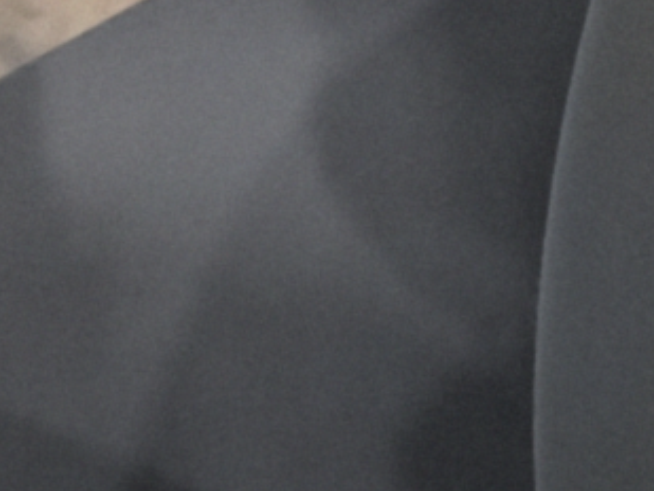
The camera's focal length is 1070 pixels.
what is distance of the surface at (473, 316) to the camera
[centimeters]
Its depth is about 18.0 centimeters.
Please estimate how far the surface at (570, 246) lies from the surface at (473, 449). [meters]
That's roughly 0.069 meters.
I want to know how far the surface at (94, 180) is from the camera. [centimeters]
Depth: 16.8 centimeters.
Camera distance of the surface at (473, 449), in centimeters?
It's roughly 18.2 centimeters from the lens.
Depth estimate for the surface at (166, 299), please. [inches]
It's roughly 6.8 inches from the lens.
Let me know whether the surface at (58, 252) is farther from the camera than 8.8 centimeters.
yep
